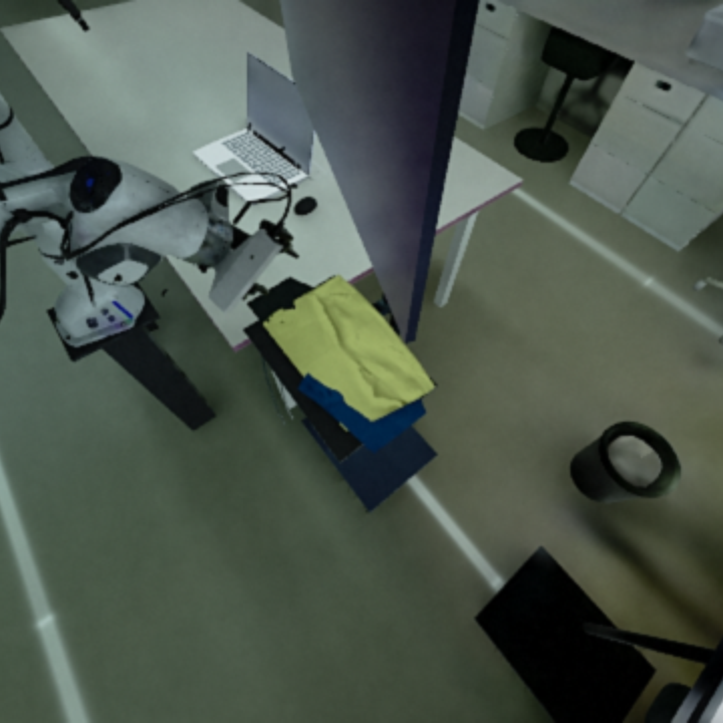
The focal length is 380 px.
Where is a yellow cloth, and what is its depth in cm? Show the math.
Pixel: (334, 342)
Endpoints: (297, 389), (384, 319)
Size in pixels = sqrt((384 - 297)**2 + (389 - 319)**2) = 112 px
Real size ~ 25.5 cm
Depth = focal length * real size / size in pixels = 380 * 25.5 / 112 = 86.5 cm
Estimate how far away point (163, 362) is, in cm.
124.3
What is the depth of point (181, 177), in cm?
135.4
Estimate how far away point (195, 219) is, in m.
0.510
